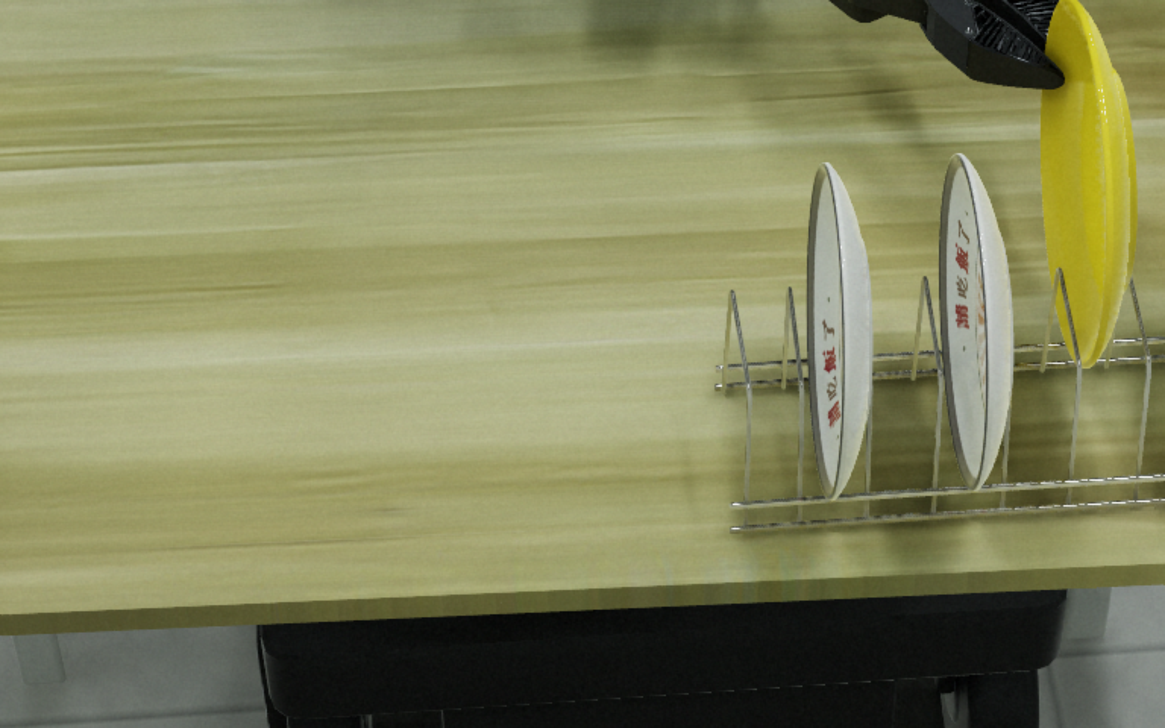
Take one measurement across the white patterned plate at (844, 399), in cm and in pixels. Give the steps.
Real size ≈ 16.3 cm
Opposite edges: (839, 177), (839, 494)
Apparent size = 494 - 177 = 317 px
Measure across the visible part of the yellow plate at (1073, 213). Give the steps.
Real size ≈ 18.7 cm
Opposite edges: (1089, 15), (1089, 368)
Apparent size = 368 - 15 = 353 px
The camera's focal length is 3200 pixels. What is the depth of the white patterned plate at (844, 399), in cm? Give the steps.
Distance = focal length · real size / apparent size = 3200 · 16.3 / 317 = 164.5 cm
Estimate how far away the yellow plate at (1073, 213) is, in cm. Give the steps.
Distance = focal length · real size / apparent size = 3200 · 18.7 / 353 = 169.5 cm
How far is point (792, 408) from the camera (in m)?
1.785
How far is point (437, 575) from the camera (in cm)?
170.7
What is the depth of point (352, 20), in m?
2.025
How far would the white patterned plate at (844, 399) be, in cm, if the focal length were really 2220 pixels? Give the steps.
Distance = focal length · real size / apparent size = 2220 · 16.3 / 317 = 114.2 cm
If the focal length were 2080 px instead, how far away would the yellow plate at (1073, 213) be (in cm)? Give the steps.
Distance = focal length · real size / apparent size = 2080 · 18.7 / 353 = 110.2 cm
